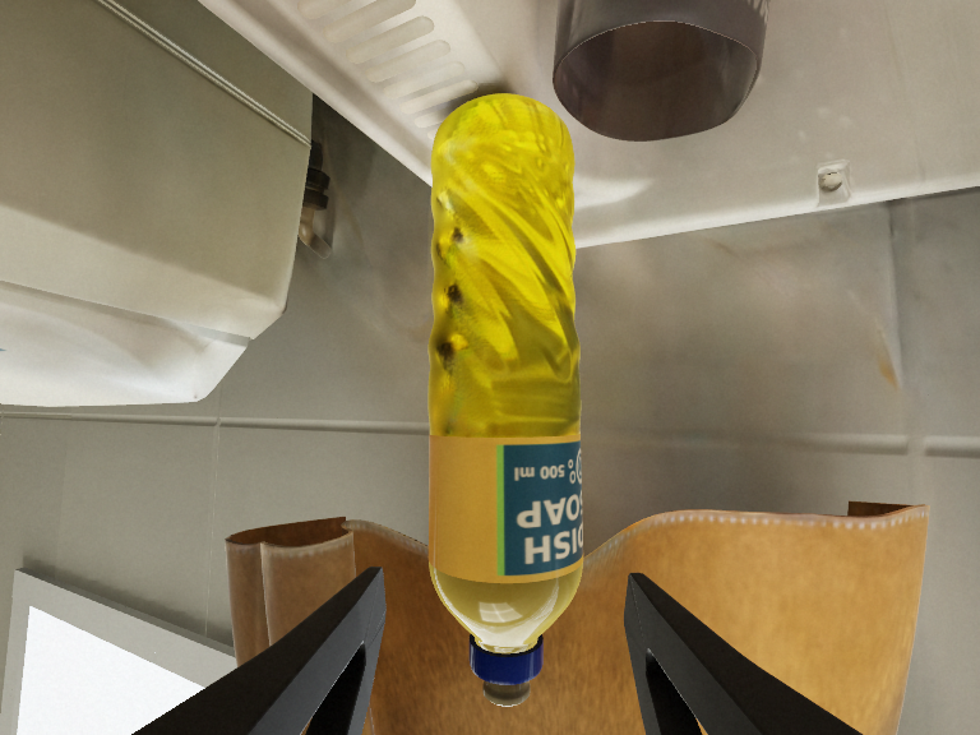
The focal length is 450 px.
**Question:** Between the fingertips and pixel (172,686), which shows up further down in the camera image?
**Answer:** Pixel (172,686) is further down in the camera image.

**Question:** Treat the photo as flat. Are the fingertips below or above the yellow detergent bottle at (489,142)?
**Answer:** In the photo, the fingertips are below the yellow detergent bottle at (489,142).

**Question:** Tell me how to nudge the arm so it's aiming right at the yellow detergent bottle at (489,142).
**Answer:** 0.3 in left and 4.3 in up, roughly.

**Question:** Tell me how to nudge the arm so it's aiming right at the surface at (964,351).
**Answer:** 8.4 in right and 0.9 in up, roughly.

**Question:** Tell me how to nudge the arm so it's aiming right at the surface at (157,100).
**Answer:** 6.7 in left and 5.4 in up, roughly.

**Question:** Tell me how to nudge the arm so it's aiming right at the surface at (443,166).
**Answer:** 1.0 in left and 4.0 in up, roughly.

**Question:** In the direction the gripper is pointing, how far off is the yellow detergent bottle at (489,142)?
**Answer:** Around 4.1 in to go.

